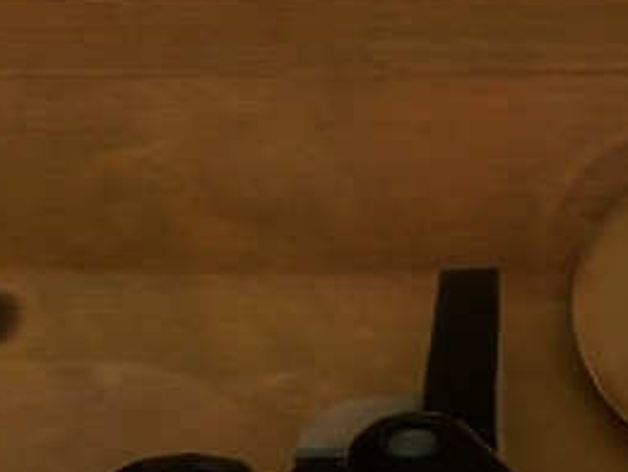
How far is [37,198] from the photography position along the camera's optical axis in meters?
0.221

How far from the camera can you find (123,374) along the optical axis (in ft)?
0.667

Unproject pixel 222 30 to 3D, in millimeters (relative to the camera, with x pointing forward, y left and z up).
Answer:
(240, 16, 36)

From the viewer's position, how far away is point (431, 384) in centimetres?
13.3

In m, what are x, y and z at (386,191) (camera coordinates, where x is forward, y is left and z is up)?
(0.213, -0.011, 0.007)

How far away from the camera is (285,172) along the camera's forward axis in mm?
218

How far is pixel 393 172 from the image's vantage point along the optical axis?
215 millimetres

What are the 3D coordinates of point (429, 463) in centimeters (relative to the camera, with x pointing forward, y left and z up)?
(11.3, -1.0, -1.9)

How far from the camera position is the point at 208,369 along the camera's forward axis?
202 mm

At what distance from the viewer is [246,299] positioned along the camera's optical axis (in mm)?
207

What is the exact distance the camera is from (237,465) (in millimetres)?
117

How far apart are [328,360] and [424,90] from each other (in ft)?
0.165

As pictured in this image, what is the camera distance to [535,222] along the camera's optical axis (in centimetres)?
20.7
